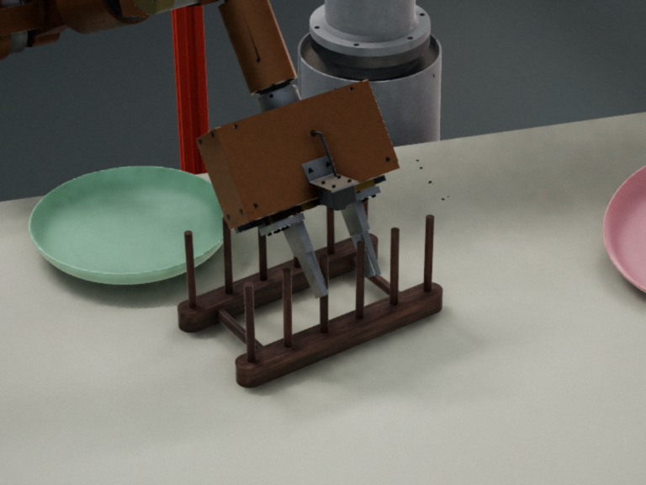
estimated 3D distance, the surface at (231, 141) to the wooden dish rack at (277, 353) (feet): 0.6
estimated 3D distance, the surface at (438, 79) to the surface at (600, 341) (feet): 1.7
measured distance the surface at (245, 466) to the surface at (162, 429) (feet): 0.3
the wooden dish rack at (277, 353) distance to camera (feet): 5.1
straight-line distance the surface at (149, 154) to the surface at (180, 45) (feet): 2.6
depth to the surface at (180, 45) (feet): 8.6
more remote of the surface at (438, 79) and the surface at (600, 341): surface at (438, 79)
the surface at (149, 154) camera range (feet): 11.1
